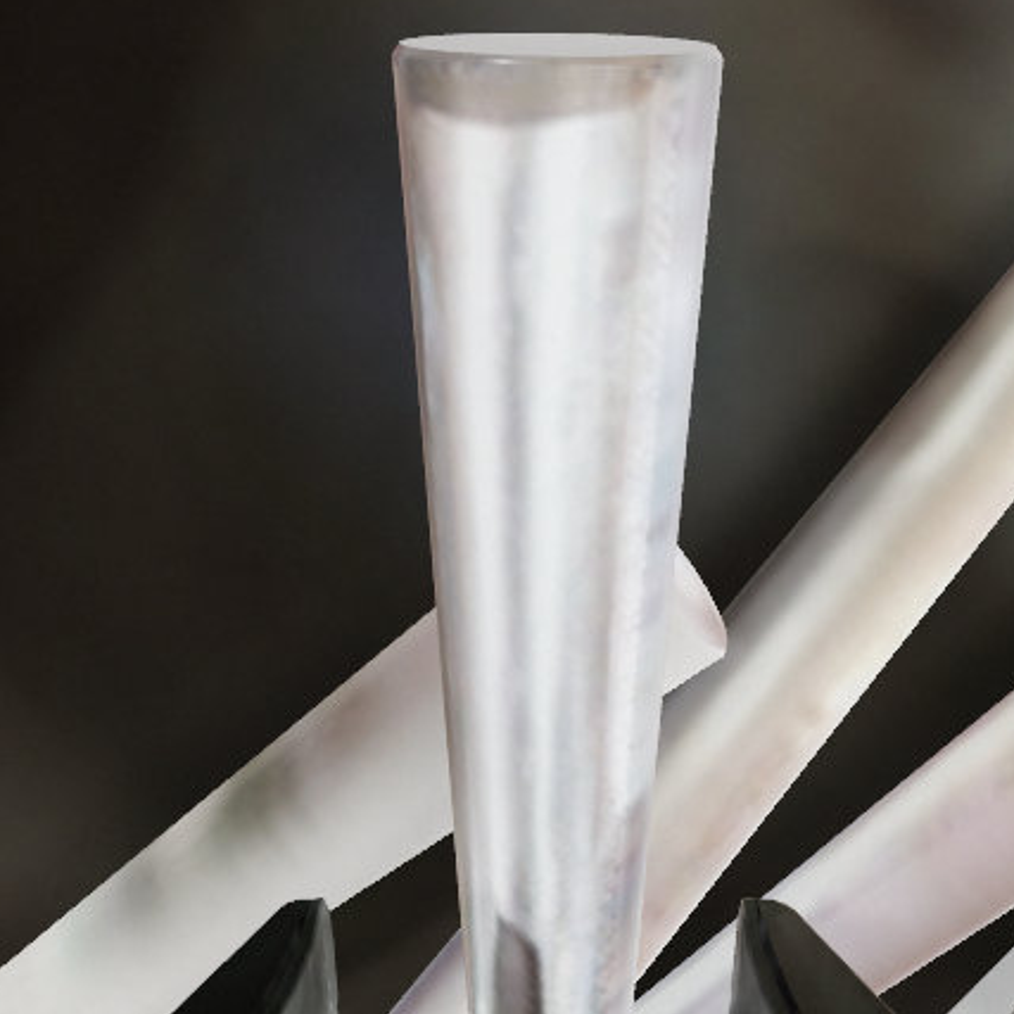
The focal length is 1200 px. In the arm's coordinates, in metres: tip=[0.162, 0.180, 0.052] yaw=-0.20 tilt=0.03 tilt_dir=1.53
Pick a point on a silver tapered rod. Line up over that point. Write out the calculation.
Silver tapered rod: pixel (571, 466)
Where the gripper would land: (528, 883)
Gap right in the picture ~ 0.003 m
Gap up in the picture ~ 0.040 m
Picture right, in the arm's axes = (cos(yaw), sin(yaw)) = (cos(-0.20), sin(-0.20)) = (0.980, -0.199)
Picture up, in the arm's axes = (-sin(yaw), cos(yaw)) = (0.199, 0.980)
Move = gap right * picture right + gap up * picture up = 0.003 * (0.980, -0.199) + 0.040 * (0.199, 0.980) = (0.011, 0.039) m
Goal = tip + move = (0.162, 0.180) + (0.011, 0.039) = (0.173, 0.219) m
Length of the move = sqrt(0.011**2 + 0.039**2) = 0.041 m
Lined up before moving (within 0.02 m)? 0.041 >= 0.02, so no
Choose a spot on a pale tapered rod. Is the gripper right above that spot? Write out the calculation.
Pale tapered rod: pixel (720, 725)
Where the gripper would land: (528, 883)
Gap right in the picture ~ 0.020 m
Gap up in the picture ~ 0.001 m
Picture right, in the arm's axes = (cos(yaw), sin(yaw)) = (cos(-0.20), sin(-0.20)) = (0.980, -0.199)
Picture up, in the arm's axes = (-sin(yaw), cos(yaw)) = (0.199, 0.980)
Move = gap right * picture right + gap up * picture up = 0.020 * (0.980, -0.199) + 0.001 * (0.199, 0.980) = (0.020, -0.003) m
Goal = tip + move = (0.162, 0.180) + (0.020, -0.003) = (0.182, 0.177) m
Length of the move = sqrt(0.020**2 + (-0.003)**2) = 0.02022 m
Lined up (within 0.02 m)? 0.02022 >= 0.02, so no
